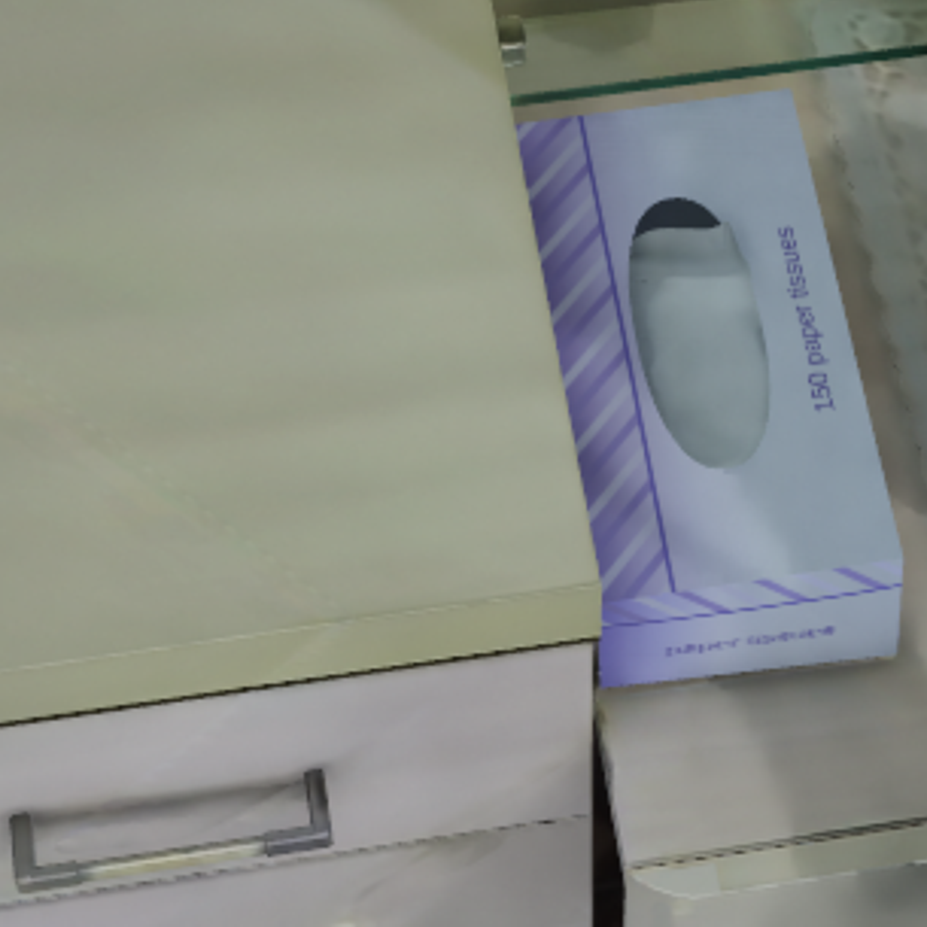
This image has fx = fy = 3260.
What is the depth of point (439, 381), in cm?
112.0
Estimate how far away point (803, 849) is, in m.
1.14
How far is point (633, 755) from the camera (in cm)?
116.0
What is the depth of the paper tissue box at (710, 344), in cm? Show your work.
Actual size ≈ 4.5 cm
Edges: (641, 358), (762, 334)
Apparent size = √((762 − 641)² + (358 − 334)²) = 123 px
Distance from the camera = focal length × actual size / apparent size = 3260 × 4.5 / 123 = 119.3 cm
